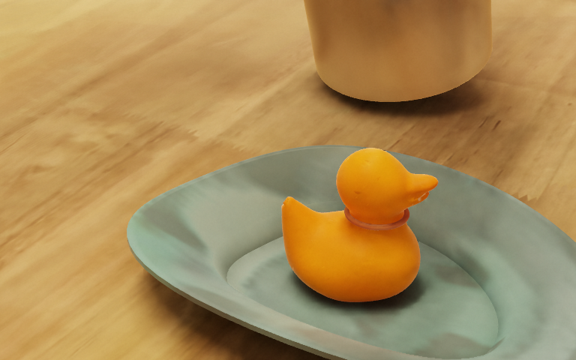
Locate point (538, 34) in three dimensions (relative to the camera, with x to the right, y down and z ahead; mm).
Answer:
(146, -85, 569)

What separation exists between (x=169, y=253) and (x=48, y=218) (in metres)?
0.077

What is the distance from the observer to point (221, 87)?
49.9 centimetres

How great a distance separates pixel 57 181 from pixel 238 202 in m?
0.091

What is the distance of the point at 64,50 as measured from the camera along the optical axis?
53.9 cm

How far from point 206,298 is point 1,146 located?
17.9 cm

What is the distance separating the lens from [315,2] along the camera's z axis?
1.495 ft

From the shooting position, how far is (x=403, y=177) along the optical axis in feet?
1.050

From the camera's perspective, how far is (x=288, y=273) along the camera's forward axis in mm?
351

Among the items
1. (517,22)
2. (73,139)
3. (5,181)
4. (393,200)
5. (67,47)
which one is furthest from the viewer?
(517,22)

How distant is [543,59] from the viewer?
1.760ft

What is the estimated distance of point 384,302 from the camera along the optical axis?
33.6 cm

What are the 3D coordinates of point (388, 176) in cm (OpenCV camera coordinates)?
(3.3, -0.1, 31.6)

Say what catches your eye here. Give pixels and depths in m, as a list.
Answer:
- orange duck toy (340, 250): 0.327 m

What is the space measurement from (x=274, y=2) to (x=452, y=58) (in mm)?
186

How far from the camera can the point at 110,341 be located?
0.321 meters

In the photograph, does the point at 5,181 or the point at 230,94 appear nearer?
the point at 5,181

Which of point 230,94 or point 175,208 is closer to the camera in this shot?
point 175,208
